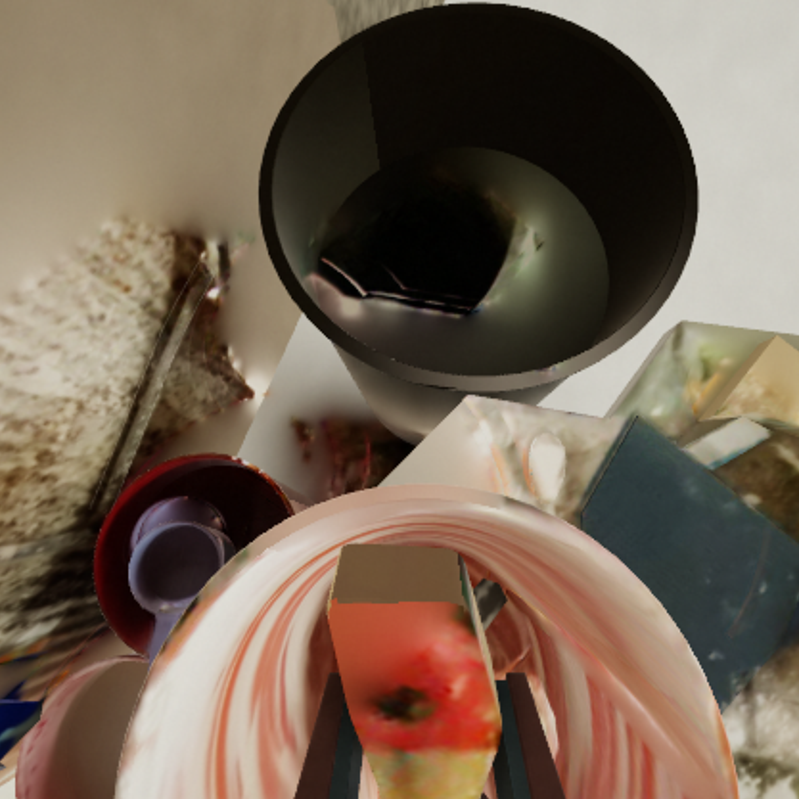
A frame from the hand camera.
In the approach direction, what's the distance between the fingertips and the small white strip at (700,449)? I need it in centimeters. 25 centimetres
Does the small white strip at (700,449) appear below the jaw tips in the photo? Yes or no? no
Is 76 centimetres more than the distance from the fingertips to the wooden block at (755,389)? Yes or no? yes
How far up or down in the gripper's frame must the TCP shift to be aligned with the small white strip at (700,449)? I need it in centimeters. down: 6 centimetres
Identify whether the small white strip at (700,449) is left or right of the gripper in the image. right
